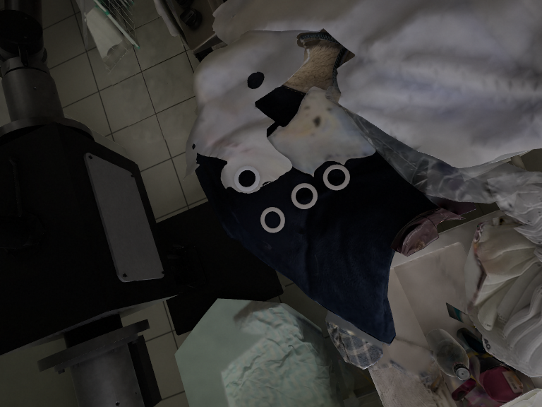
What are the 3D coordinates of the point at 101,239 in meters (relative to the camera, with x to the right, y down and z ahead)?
(-0.244, 0.051, 0.497)

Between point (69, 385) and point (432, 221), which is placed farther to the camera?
point (69, 385)

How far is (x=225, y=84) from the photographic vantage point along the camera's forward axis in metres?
0.815

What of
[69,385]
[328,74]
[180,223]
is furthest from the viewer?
[69,385]

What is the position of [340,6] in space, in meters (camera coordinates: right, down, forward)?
(0.146, -0.413, 0.723)

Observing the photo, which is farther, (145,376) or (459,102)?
(459,102)

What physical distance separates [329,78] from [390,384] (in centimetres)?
74.5

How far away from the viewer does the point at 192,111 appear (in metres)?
2.021

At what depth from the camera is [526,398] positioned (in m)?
0.793

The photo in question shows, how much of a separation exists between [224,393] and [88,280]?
3.513ft

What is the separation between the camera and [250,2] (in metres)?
0.931

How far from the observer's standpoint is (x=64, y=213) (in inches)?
18.77

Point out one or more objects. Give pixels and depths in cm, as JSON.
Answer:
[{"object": "maroon pouch", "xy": [423, 224], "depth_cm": 60.0}, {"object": "white ring", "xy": [257, 174], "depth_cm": 74.3}]

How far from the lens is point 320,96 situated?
749mm

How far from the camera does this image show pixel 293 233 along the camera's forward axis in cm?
75.1

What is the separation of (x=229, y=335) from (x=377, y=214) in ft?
2.909

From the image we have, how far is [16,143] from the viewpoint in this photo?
1.665ft

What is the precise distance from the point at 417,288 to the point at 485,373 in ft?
0.961
